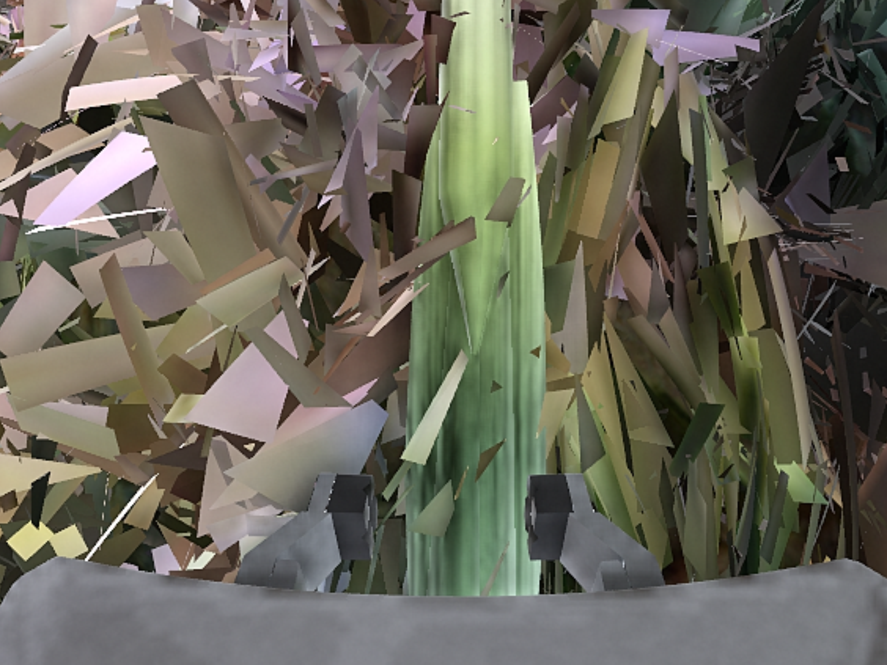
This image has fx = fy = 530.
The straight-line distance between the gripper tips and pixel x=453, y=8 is 14 cm.
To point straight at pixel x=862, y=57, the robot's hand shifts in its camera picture up.
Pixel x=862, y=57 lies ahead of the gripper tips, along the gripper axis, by 13 cm.
